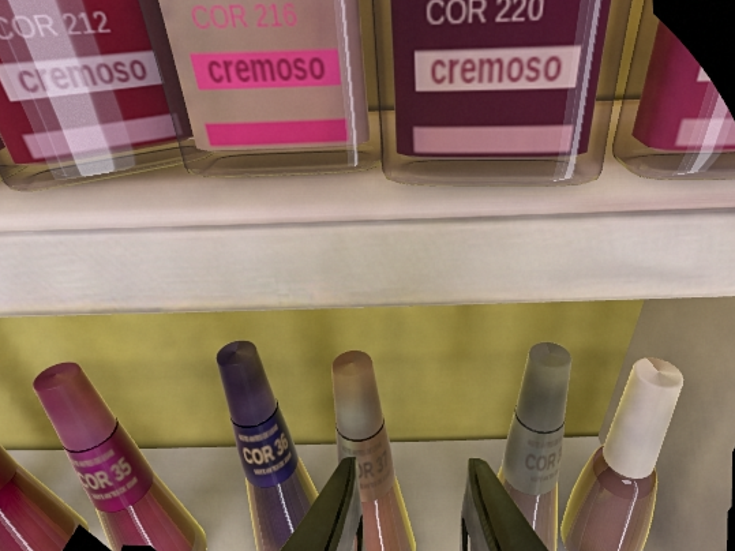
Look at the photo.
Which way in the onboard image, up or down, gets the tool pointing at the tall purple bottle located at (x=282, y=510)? Down
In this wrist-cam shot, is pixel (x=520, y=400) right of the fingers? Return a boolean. True
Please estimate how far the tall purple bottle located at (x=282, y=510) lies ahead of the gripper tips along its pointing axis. Roughly 1.0 inches
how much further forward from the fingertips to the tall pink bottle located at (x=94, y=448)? Roughly 0.7 inches
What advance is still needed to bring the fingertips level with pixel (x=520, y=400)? Roughly 0.9 inches
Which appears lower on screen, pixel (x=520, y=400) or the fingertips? The fingertips
